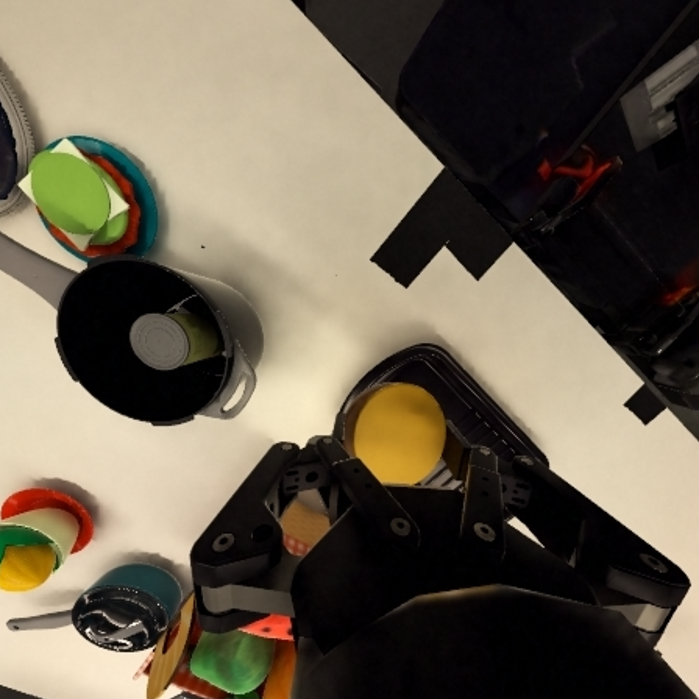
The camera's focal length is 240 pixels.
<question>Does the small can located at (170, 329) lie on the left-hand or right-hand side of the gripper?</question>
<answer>left</answer>
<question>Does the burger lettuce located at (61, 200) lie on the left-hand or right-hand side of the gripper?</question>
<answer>left</answer>
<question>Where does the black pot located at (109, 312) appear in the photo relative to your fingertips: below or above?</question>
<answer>above</answer>
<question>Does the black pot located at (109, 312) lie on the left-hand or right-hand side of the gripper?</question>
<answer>left</answer>
